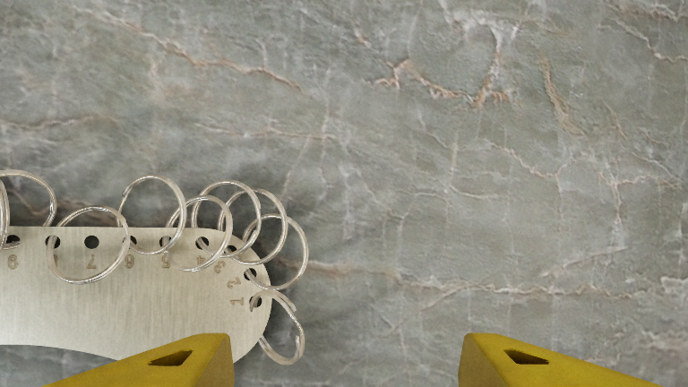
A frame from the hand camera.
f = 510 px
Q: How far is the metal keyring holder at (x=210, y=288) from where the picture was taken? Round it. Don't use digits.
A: fifteen centimetres
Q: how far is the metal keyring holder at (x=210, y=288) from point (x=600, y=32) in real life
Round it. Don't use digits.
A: sixteen centimetres
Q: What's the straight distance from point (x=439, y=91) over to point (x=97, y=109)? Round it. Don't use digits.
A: eleven centimetres
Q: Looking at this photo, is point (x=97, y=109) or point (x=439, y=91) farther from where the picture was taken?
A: point (x=439, y=91)
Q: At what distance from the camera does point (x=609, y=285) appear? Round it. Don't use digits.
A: nineteen centimetres
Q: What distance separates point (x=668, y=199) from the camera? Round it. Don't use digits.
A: nineteen centimetres
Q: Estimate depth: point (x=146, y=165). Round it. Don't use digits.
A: fifteen centimetres
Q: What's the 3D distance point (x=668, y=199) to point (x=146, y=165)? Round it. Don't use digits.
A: nineteen centimetres
